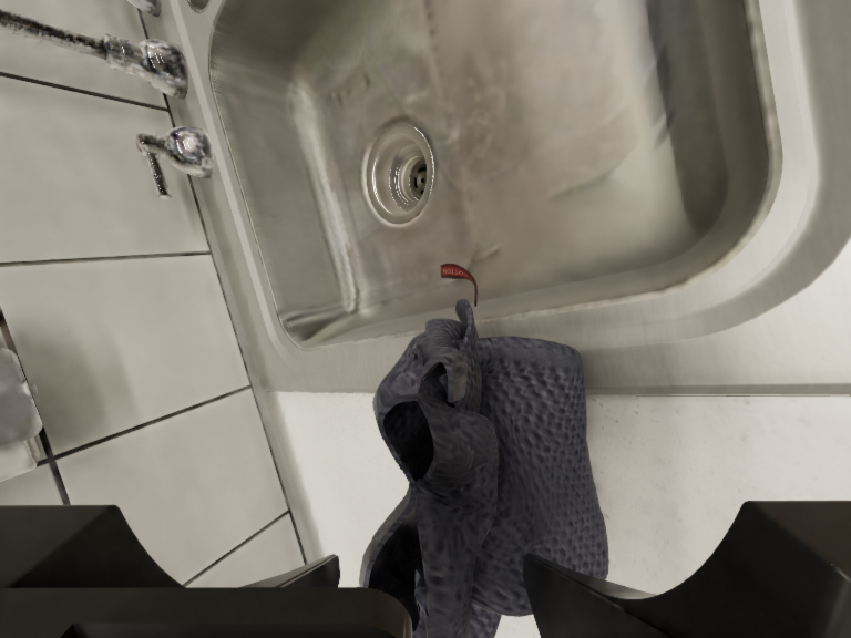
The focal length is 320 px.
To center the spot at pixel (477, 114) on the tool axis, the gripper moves two inches right and ten inches up.
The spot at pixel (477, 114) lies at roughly twelve inches from the camera.
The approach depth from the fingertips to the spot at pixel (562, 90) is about eight inches.
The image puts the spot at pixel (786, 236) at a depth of five inches.
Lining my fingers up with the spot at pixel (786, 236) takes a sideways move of five inches right.
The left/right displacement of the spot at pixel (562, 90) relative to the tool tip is four inches right.
